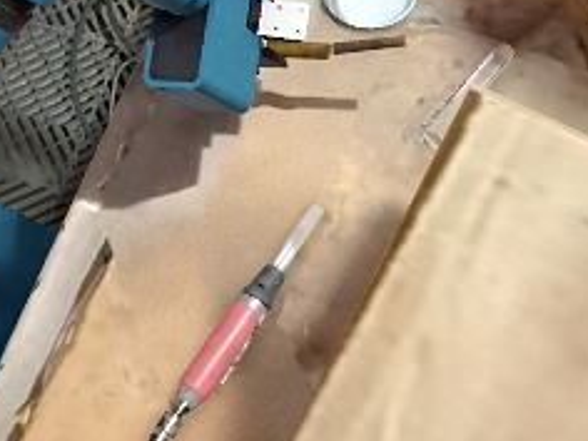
Give me the depth of the spot at pixel (474,153). Answer in a sentence. In camera coordinates, the spot at pixel (474,153) has a depth of 606 millimeters.
Is the spot at pixel (237,23) in excess of 1000 millimeters from the lens? No.
Which has the larger distance to the camera, the spot at pixel (387,302) or the spot at pixel (295,33)? Answer in a sentence. For the spot at pixel (387,302) versus the spot at pixel (295,33), the deeper object is the spot at pixel (295,33).
please estimate depth for the spot at pixel (487,297)
Answer in a sentence. Looking through the camera, the spot at pixel (487,297) is about 568 millimeters away.
